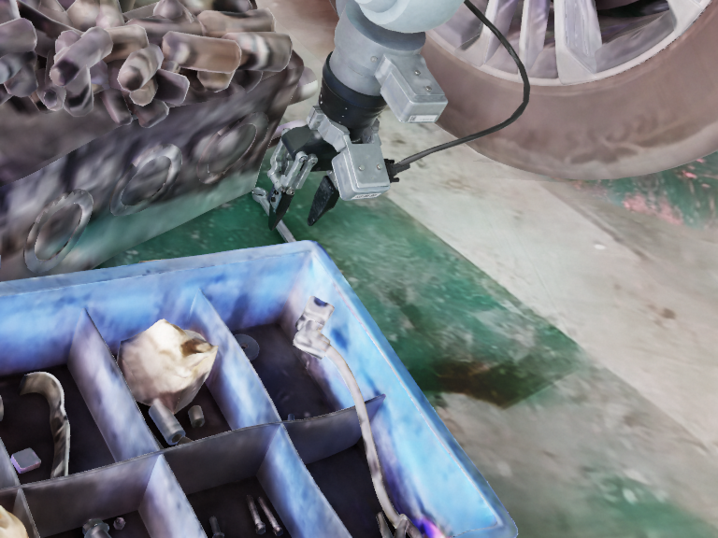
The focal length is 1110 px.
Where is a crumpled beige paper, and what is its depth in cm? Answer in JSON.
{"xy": [169, 361], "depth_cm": 87.9}
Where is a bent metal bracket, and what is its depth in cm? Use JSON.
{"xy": [50, 383], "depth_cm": 86.5}
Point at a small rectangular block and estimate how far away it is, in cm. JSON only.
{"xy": [20, 460], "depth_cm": 81.8}
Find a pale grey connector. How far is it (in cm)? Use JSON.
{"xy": [322, 310], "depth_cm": 91.1}
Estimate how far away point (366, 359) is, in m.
0.93
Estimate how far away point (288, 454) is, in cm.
84.2
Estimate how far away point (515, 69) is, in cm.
128.2
